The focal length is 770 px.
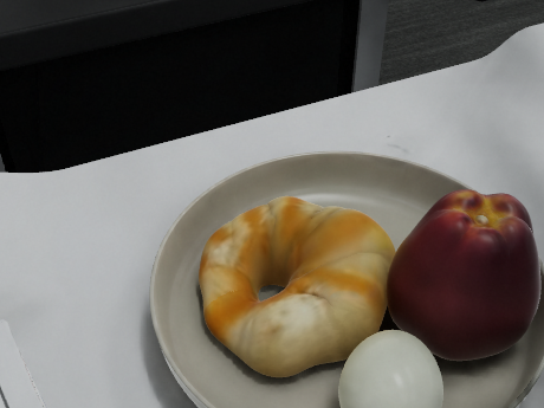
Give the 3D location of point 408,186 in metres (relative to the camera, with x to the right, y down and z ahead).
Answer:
(0.084, -0.011, 0.476)

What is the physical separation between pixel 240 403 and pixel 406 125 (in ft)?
0.839

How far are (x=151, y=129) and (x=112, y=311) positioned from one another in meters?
0.368

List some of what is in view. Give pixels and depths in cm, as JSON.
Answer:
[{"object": "white egg", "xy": [392, 367], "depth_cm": 33.8}, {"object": "dark red fruit", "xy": [472, 306], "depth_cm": 35.9}]

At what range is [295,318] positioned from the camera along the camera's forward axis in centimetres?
37.8

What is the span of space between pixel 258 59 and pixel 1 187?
339 mm

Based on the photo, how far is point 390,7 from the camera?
2.159m

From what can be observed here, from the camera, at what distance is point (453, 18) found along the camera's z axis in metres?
2.119

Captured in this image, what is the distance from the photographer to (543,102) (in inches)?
22.49

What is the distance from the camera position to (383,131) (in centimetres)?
54.5

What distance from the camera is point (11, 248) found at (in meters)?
0.461

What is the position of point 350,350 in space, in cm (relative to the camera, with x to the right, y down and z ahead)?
(3.9, 7.4, 38.5)

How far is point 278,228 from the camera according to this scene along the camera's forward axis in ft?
1.352

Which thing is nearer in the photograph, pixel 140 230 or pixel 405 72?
pixel 140 230

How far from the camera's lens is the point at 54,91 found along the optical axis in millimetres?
695

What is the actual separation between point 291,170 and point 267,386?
0.144m

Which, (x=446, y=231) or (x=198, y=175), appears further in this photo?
(x=198, y=175)

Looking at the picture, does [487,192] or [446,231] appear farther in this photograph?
[487,192]
